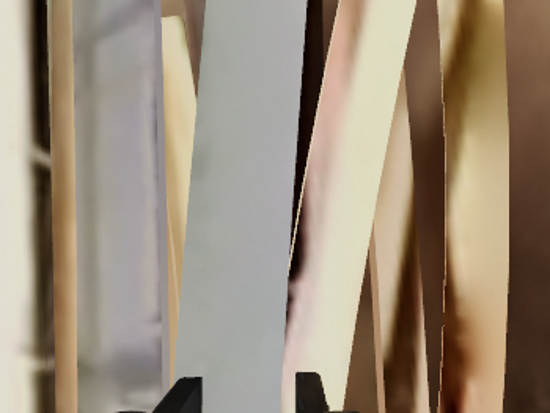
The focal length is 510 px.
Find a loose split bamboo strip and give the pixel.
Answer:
(473, 11)

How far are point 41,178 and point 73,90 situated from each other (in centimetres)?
3.2

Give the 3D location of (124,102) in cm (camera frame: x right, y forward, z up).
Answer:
(-4.8, 16.5, 3.3)

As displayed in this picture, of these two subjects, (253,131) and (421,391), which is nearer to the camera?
(253,131)

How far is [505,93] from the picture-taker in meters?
0.163

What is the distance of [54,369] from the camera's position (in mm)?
170

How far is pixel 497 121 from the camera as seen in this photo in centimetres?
16.4

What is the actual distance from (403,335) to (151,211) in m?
0.092

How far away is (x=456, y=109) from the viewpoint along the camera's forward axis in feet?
0.549

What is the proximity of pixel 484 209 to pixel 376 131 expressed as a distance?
0.149ft

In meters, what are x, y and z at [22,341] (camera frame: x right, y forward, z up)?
(-0.080, 0.165, -0.043)

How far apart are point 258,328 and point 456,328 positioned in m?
0.074

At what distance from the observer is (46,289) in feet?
0.551

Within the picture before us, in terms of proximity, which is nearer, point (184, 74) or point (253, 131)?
point (253, 131)

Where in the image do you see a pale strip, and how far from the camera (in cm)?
(238, 401), 13.4 cm

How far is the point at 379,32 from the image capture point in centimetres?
15.8

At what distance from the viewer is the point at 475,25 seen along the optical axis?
16.3 cm

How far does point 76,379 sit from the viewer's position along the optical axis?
0.568ft
